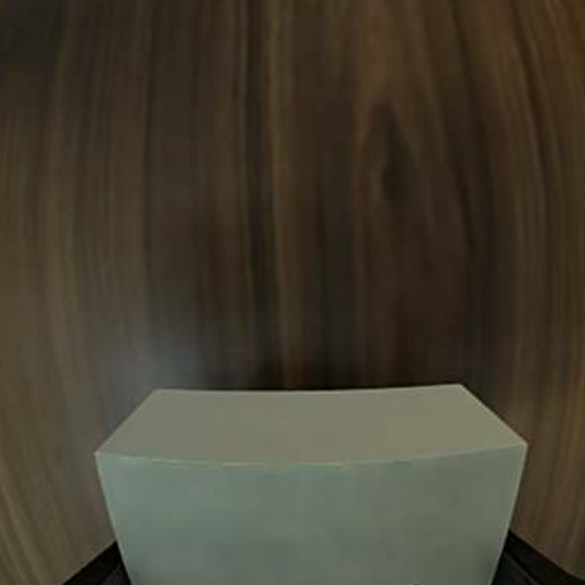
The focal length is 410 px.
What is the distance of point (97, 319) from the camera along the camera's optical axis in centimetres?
14.4

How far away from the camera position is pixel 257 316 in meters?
0.146

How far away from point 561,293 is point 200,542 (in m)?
0.167

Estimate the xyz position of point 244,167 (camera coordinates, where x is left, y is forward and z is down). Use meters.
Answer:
(0.018, 0.140, -0.045)

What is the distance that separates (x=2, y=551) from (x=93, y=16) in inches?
10.81

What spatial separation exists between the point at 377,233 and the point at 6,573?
0.275 metres

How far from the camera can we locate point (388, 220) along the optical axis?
14.5cm

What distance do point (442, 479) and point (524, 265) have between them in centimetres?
12.0

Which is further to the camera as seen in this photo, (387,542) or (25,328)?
(25,328)

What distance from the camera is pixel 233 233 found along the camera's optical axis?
143mm

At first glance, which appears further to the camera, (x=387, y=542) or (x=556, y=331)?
(x=556, y=331)

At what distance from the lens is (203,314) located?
14.5 centimetres

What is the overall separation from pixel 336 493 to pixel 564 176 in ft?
0.535

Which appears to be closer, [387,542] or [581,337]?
[387,542]

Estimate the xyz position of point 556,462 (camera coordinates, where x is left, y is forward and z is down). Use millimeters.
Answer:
(-131, 160, 86)

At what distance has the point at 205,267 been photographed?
14.4cm

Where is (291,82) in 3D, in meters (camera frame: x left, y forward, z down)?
(0.001, 0.137, -0.078)

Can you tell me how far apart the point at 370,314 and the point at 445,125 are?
0.080 metres

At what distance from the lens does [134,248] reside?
14.2 cm

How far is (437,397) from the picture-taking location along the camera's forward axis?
0.087 m

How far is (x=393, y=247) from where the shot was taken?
14.6 centimetres
